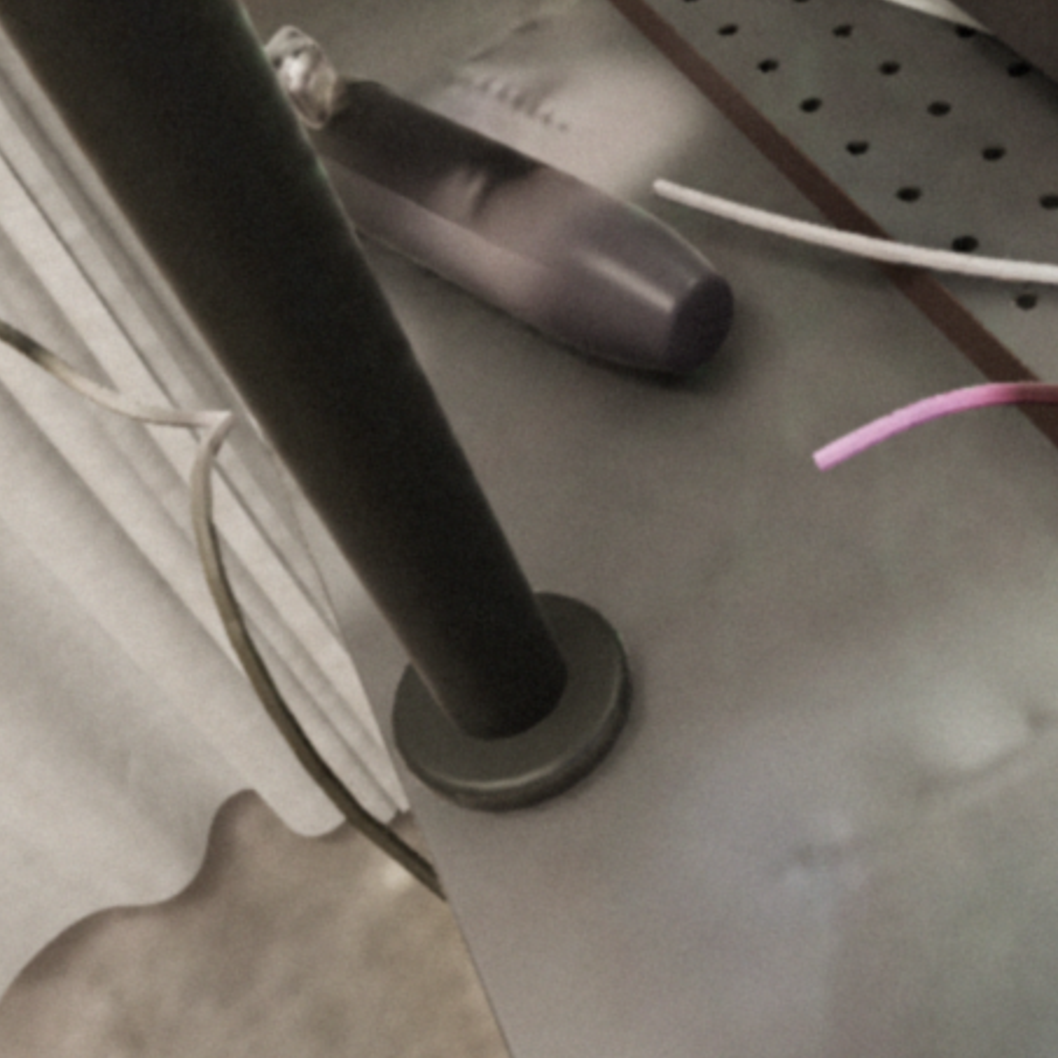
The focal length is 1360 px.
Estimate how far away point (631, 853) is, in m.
0.266
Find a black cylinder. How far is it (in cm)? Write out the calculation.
Location: (440, 169)
Edge pixels: (450, 280), (518, 149)
Size in the image = √((518 − 450)² + (280 − 149)²) = 148 px
Real size ≈ 3.8 cm
Depth = focal length × real size / size in the image = 1360 × 3.8 / 148 = 34.9 cm
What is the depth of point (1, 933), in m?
1.095
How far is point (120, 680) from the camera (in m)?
1.053
